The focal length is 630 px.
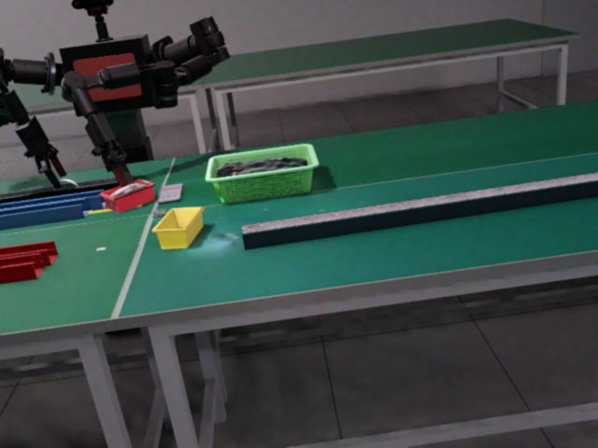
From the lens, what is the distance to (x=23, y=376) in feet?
7.27

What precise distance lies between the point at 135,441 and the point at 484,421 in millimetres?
1113

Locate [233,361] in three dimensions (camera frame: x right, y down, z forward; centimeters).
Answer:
(-25.3, 52.9, 240.6)

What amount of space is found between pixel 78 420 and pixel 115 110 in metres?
1.17

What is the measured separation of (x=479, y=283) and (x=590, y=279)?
1.51 meters

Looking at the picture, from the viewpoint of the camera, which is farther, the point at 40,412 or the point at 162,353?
the point at 40,412

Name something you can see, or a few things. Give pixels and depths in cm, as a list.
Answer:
- grey metal rail [363,217]: 155.3 cm
- blue rail [29,217]: 189.0 cm
- red rail [18,269]: 153.0 cm
- yellow container [170,235]: 160.1 cm
- red plastic basket [143,195]: 195.7 cm

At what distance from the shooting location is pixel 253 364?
7.787 ft

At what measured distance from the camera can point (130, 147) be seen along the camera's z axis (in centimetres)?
254.9

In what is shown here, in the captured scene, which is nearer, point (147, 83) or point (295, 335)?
point (295, 335)

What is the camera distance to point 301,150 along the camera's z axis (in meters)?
2.05

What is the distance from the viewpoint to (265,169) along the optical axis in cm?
187.7

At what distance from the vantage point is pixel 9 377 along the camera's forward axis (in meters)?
2.21

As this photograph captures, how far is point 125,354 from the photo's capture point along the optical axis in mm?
2223

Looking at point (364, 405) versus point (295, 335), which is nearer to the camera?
point (364, 405)

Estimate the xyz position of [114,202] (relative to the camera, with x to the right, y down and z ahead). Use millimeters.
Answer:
(-561, -67, 1906)

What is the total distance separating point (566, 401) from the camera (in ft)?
6.52

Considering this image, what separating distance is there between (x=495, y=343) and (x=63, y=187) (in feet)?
5.36
